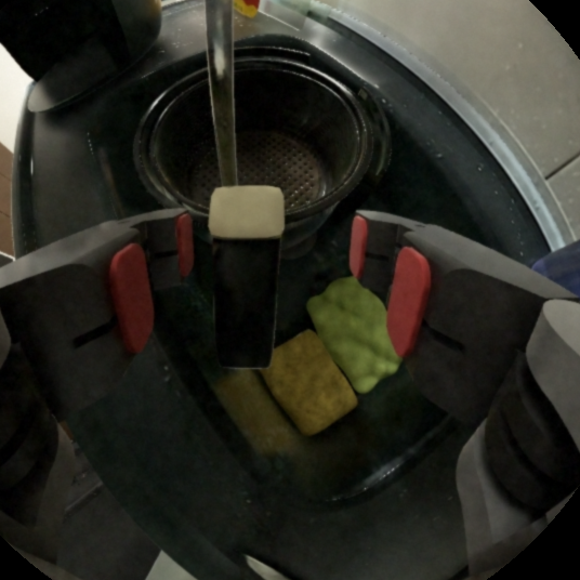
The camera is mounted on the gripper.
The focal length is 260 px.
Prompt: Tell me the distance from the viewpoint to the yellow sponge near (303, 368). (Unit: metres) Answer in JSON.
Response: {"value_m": 0.25}

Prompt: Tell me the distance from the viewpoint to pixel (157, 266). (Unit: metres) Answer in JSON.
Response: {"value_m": 0.12}

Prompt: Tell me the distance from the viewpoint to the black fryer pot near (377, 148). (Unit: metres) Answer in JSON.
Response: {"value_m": 0.20}

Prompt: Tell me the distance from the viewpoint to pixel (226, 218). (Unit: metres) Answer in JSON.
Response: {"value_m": 0.15}

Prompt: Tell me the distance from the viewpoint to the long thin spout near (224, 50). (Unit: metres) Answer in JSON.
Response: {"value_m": 0.06}

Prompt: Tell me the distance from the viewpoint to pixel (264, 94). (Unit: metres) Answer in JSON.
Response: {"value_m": 0.26}

